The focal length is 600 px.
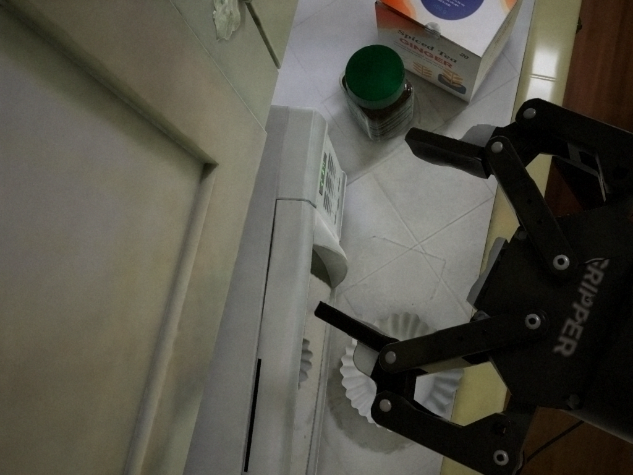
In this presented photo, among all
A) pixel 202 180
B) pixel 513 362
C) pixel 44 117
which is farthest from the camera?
pixel 202 180

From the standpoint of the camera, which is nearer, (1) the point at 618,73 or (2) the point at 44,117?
(2) the point at 44,117

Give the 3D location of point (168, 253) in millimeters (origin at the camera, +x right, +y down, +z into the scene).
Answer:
(-76, 8, 309)

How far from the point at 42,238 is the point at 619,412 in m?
0.201

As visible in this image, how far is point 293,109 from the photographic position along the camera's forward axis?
0.494 m

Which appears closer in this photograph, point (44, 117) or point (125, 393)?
point (44, 117)

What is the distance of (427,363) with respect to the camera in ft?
0.786

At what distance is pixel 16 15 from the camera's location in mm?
170

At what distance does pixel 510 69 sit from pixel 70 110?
646 mm

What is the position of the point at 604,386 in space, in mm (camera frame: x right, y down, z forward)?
(95, 49, 199)

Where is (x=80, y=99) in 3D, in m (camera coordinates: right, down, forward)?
(-0.081, -0.048, 0.208)

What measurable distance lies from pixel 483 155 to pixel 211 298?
0.187m

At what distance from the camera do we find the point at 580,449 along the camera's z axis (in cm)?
150.4

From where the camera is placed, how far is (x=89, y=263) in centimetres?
23.7

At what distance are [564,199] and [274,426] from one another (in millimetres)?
1350

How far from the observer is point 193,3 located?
0.265 m

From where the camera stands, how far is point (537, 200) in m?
0.236

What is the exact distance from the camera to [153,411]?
12.49 inches

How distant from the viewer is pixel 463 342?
231 mm

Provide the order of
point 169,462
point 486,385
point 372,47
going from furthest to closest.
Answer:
point 486,385 > point 372,47 > point 169,462

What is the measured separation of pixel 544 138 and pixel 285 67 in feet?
1.863

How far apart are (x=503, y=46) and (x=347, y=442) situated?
0.512 m

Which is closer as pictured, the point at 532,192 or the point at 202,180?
the point at 532,192
